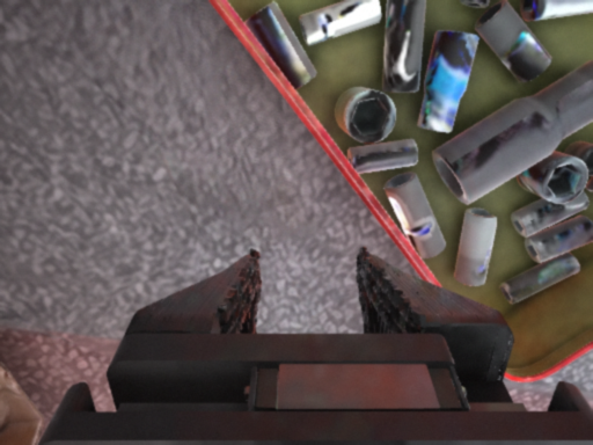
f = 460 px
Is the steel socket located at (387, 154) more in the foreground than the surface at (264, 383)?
No.

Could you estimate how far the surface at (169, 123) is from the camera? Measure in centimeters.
24.4 centimeters.

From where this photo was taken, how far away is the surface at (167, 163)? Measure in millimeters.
251 millimeters.

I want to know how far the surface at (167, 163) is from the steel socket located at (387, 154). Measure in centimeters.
11.9 centimeters.

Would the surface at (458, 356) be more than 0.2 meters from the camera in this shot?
No.

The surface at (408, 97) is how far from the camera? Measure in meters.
0.248 meters.

